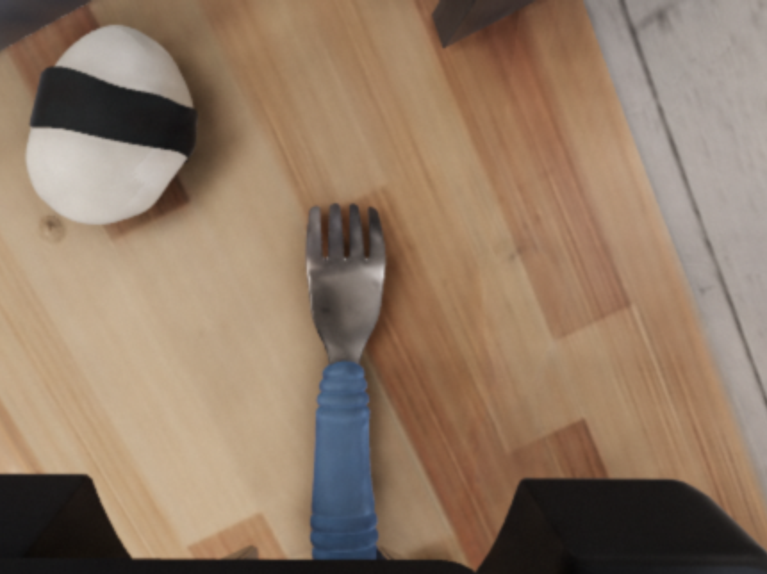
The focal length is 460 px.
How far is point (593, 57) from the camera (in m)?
0.146
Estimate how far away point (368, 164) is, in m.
0.149
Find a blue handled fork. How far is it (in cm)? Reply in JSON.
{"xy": [332, 282], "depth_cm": 14.3}
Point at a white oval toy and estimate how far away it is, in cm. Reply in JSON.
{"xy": [132, 147], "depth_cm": 12.0}
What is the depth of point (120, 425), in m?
0.160
